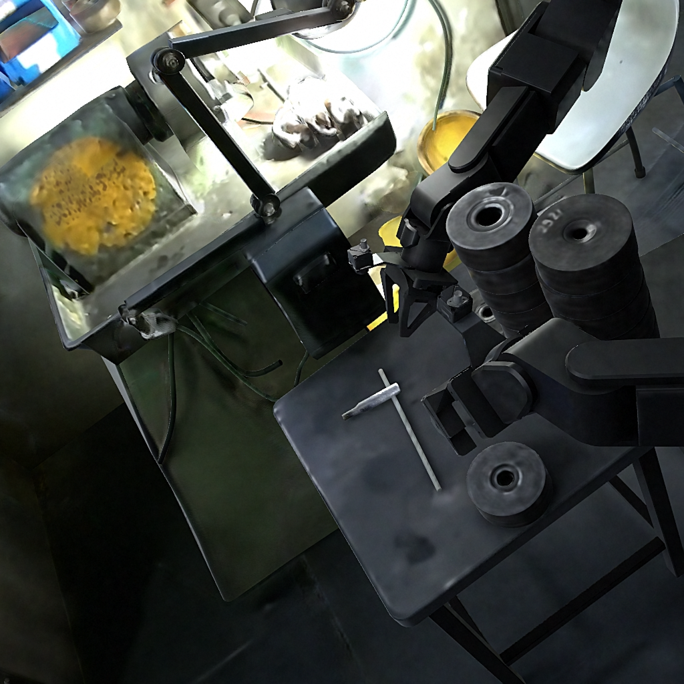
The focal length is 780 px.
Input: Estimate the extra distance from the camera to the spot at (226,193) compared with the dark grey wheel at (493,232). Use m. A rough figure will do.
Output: 0.4 m
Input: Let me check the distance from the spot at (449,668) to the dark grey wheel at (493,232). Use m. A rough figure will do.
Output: 0.9 m
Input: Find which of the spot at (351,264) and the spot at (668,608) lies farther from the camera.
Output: the spot at (668,608)
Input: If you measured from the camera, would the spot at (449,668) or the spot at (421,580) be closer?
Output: the spot at (421,580)
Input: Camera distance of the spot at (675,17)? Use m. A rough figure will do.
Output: 1.3 m
